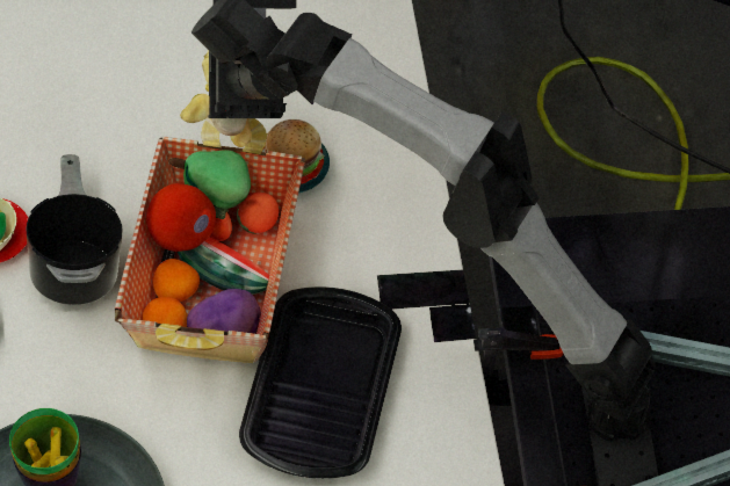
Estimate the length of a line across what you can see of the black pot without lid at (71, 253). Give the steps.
Physical size ≈ 16.9 cm
Opposite edges: (66, 303), (80, 171)
Size in pixels = √((80 - 66)² + (303 - 171)²) = 133 px
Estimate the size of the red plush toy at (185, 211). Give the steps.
Physical size ≈ 8.1 cm
Opposite edges: (155, 242), (204, 193)
Size in pixels = √((204 - 155)² + (242 - 193)²) = 69 px
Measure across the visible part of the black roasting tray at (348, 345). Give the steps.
Physical size ≈ 15.3 cm
Opposite edges: (257, 366), (383, 398)
Size in pixels = √((383 - 257)² + (398 - 366)²) = 130 px
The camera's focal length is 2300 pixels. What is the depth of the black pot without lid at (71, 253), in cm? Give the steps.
Depth = focal length × physical size / size in pixels = 2300 × 16.9 / 133 = 292.3 cm
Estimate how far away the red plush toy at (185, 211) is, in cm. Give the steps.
Depth = focal length × physical size / size in pixels = 2300 × 8.1 / 69 = 270.0 cm
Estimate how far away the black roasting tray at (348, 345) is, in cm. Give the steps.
Depth = focal length × physical size / size in pixels = 2300 × 15.3 / 130 = 270.7 cm
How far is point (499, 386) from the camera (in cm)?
279.1
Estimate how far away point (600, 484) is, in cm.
263.1
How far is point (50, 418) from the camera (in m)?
2.569
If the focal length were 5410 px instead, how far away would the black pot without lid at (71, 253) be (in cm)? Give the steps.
Depth = focal length × physical size / size in pixels = 5410 × 16.9 / 133 = 687.4 cm
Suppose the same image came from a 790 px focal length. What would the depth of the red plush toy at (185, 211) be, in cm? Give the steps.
Depth = focal length × physical size / size in pixels = 790 × 8.1 / 69 = 92.7 cm
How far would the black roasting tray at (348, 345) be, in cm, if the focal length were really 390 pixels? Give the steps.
Depth = focal length × physical size / size in pixels = 390 × 15.3 / 130 = 45.9 cm
